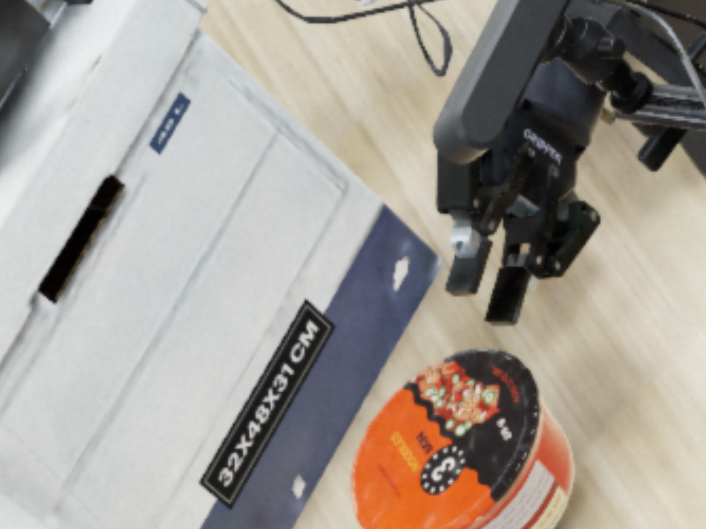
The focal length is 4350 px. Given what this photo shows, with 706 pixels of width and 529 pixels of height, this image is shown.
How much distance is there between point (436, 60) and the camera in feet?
9.859

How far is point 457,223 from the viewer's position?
8.761ft

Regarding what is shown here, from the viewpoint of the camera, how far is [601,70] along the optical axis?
239.9cm

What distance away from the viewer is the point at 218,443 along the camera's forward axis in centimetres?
276.0

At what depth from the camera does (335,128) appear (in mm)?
3033

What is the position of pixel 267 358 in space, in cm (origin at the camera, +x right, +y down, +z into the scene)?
(-5.5, 6.0, 277.8)

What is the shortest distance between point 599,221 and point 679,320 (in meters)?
0.092

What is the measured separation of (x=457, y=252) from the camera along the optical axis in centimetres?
267.1

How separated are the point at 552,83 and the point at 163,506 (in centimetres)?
36.1

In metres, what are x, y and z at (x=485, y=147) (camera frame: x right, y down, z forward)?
(0.071, -0.063, 2.341)

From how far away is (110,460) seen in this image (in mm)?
2704

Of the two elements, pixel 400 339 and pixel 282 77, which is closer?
pixel 400 339

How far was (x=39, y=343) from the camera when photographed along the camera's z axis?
266.0 cm

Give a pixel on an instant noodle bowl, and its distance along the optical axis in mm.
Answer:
[470,426], 2639 mm

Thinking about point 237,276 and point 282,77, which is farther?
point 282,77

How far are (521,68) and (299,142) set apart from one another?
43.9 cm

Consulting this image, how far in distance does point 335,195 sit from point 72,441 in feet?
0.824
